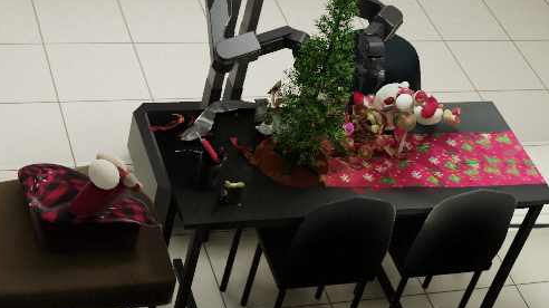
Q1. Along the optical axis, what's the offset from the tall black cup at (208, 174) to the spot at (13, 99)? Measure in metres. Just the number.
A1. 1.36

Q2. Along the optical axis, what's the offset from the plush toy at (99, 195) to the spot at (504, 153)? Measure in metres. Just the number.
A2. 0.79

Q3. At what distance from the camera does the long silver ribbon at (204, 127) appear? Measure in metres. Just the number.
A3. 4.35

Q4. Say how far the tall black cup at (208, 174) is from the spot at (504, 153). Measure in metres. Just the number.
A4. 1.33

